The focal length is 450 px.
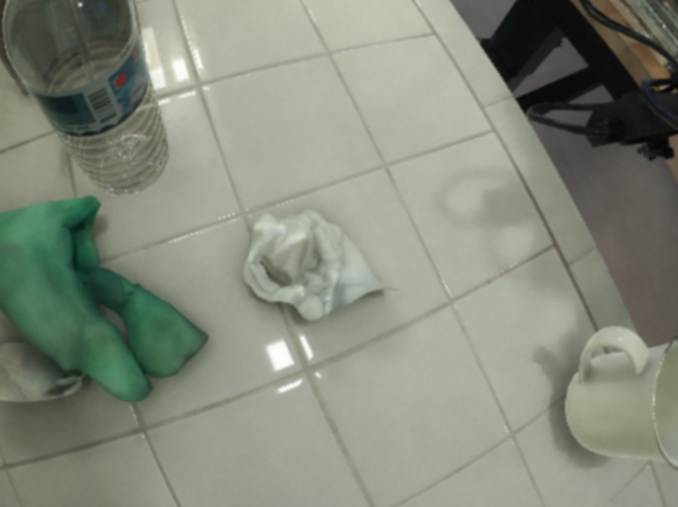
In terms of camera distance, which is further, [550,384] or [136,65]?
[550,384]

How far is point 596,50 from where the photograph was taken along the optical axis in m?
0.564

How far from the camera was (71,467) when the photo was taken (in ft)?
0.766

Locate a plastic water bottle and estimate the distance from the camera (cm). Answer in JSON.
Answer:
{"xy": [44, 36], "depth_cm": 13.3}

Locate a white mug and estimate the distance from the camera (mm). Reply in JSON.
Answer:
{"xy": [630, 421], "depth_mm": 220}

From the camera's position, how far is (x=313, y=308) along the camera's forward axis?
0.255 meters

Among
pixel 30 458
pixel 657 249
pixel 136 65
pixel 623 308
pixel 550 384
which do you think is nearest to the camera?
pixel 136 65

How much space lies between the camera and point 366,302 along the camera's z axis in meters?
0.300

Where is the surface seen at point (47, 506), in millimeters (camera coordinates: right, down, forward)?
(-188, 172, 222)

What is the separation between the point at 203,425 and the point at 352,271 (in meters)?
0.139

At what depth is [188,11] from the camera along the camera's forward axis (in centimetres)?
33.2

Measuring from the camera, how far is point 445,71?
0.367 metres

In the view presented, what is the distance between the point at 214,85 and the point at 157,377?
215 mm

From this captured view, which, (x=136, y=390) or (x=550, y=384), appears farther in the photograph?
(x=550, y=384)

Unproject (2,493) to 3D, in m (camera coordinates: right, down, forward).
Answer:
(-0.223, 0.171, 0.215)

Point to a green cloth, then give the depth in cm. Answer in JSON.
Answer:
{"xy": [50, 296], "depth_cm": 22.3}

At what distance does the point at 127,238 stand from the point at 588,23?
0.680 metres

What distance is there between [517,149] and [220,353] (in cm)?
28.6

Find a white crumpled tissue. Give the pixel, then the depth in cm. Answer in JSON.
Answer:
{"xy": [341, 275], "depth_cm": 29.3}

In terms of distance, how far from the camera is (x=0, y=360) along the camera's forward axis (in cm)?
21.9

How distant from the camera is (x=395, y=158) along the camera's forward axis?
13.12 inches
